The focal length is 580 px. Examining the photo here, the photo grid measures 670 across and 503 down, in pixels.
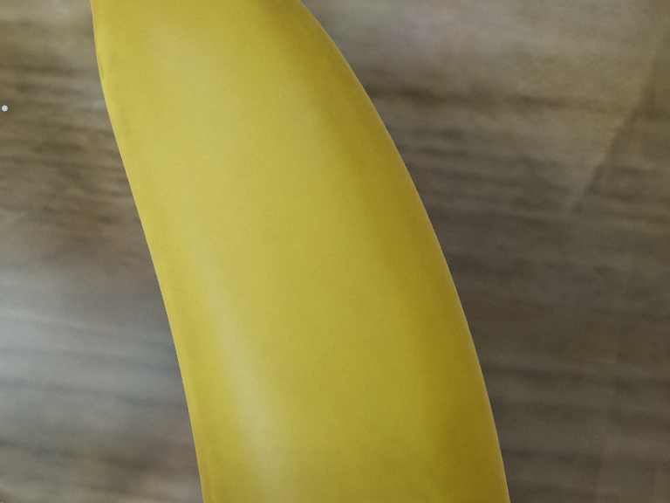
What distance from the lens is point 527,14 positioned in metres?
0.135

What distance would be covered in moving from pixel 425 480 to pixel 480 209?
8.7 centimetres

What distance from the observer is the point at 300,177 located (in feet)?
0.197

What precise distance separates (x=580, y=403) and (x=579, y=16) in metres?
0.089

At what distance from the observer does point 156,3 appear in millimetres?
64

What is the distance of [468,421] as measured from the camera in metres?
0.063

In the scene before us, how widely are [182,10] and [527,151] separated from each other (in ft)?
0.308

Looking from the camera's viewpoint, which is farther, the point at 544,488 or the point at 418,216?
the point at 544,488

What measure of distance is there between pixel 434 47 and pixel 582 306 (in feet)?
0.226

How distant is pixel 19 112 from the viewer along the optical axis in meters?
0.140

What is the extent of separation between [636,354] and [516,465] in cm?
3.7

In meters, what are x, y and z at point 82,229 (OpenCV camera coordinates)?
(-0.060, -0.005, 0.139)

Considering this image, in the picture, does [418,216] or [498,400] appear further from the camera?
[498,400]

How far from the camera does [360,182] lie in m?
0.063

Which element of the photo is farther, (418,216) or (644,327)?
(644,327)

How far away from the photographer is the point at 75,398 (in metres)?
0.138

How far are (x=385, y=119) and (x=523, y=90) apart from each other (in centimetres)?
3.3

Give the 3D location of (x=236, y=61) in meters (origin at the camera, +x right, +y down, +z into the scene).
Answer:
(-0.010, -0.020, 0.062)

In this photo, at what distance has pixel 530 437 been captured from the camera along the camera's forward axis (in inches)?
5.27

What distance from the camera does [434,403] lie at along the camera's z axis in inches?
2.38

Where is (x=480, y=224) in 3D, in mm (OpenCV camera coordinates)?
(34, -6, 135)
